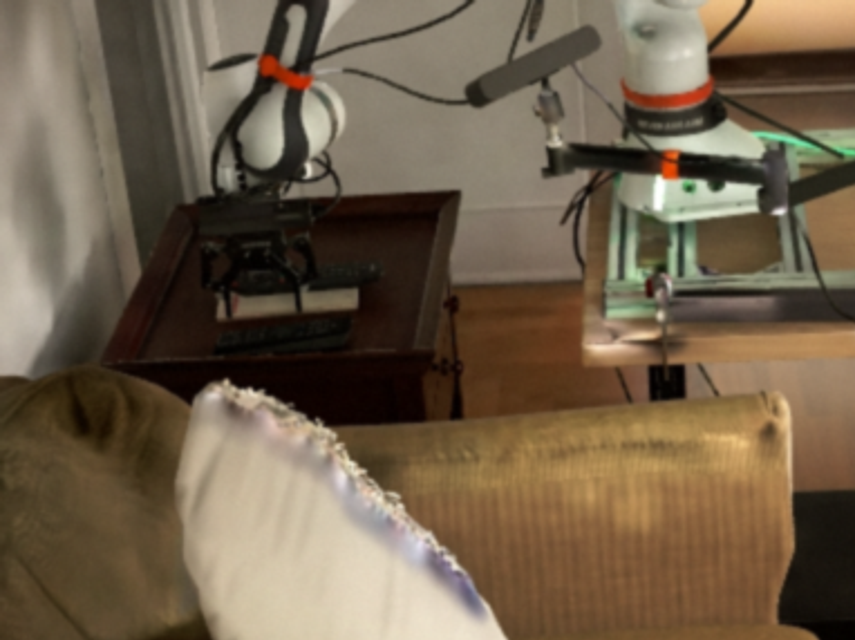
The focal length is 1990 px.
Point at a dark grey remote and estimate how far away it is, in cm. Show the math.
Position in the image: (307, 334)
Edge pixels: (215, 347), (351, 330)
Apparent span = sqrt((351 - 215)^2 + (347 - 330)^2) = 137 px
Actual span: about 17.7 cm
Depth = focal length * actual span / apparent span = 1990 * 17.7 / 137 = 257.1 cm
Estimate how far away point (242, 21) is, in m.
3.936
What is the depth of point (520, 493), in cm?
216.7
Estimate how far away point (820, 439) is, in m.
3.563
